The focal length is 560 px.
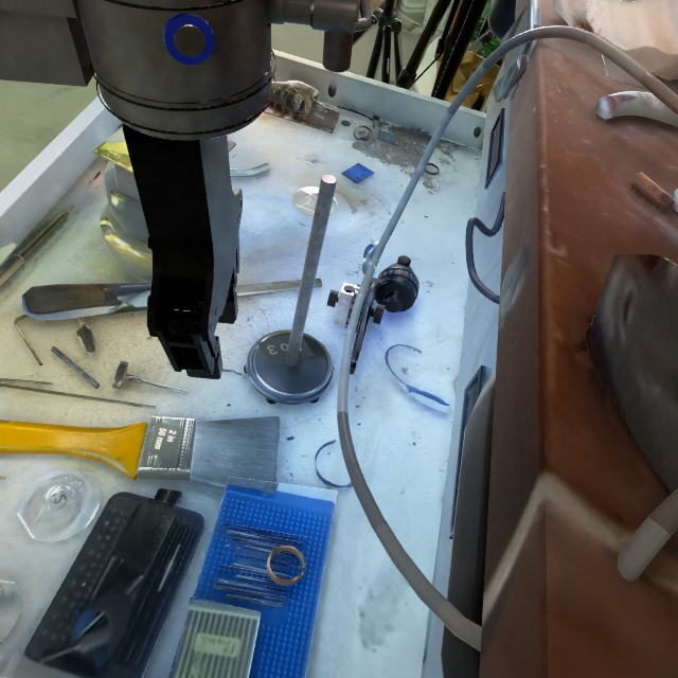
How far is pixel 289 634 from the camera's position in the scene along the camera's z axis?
0.338 m

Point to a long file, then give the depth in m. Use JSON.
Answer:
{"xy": [39, 306], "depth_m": 0.439}

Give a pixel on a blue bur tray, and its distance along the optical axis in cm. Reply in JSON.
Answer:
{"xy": [288, 655], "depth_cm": 33.0}

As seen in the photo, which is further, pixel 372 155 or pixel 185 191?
pixel 372 155

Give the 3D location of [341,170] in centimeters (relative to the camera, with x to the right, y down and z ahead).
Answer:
(0.3, -20.0, 65.9)

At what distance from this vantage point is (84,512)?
1.209ft

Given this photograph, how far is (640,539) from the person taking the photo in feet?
0.389

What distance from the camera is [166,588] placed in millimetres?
347

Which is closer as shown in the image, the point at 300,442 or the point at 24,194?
the point at 300,442

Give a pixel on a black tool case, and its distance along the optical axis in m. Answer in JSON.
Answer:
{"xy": [97, 607], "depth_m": 0.334}

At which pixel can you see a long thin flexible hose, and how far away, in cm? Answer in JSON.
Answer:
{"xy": [427, 593], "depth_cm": 15.8}

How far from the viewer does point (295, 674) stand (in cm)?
32.5

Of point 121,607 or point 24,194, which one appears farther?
point 24,194

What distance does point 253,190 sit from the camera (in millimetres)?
607

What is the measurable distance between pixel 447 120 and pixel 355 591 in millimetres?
312

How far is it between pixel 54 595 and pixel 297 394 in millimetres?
208

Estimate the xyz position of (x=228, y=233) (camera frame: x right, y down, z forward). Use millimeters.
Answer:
(-51, -48, 255)

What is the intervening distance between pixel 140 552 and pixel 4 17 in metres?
0.304

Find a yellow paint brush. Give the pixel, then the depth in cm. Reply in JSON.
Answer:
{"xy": [176, 444], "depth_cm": 39.8}

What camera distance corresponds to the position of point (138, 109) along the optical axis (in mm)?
170

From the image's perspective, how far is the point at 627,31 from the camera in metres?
0.282

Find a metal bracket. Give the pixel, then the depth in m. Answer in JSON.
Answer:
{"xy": [515, 71], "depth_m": 0.301}

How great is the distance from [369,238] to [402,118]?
23.7 cm
